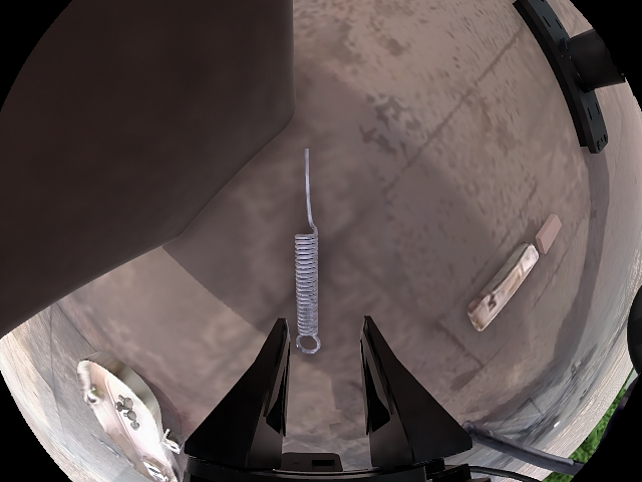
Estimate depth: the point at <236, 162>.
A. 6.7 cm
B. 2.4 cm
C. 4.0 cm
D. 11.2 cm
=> D
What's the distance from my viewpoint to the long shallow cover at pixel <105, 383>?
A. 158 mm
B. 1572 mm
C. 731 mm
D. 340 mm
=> A
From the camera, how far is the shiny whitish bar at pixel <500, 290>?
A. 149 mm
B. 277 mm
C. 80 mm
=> A
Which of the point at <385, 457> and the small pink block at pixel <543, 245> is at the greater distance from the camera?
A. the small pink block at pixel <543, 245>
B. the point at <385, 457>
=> A
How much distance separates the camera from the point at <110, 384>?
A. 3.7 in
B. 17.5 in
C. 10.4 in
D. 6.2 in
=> D
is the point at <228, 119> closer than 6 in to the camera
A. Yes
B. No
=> A
